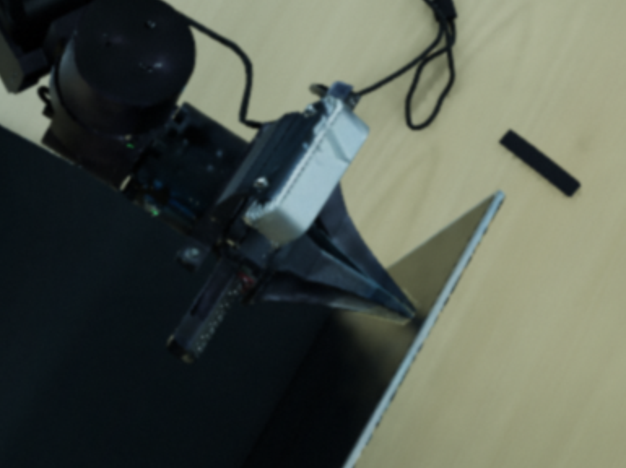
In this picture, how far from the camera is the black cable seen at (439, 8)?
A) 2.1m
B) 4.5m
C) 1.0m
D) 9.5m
A

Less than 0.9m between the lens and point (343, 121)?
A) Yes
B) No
B

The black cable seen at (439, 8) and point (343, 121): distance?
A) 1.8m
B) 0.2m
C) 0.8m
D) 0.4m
D

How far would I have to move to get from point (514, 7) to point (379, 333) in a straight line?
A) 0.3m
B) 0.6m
A

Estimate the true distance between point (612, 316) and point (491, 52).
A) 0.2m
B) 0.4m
A

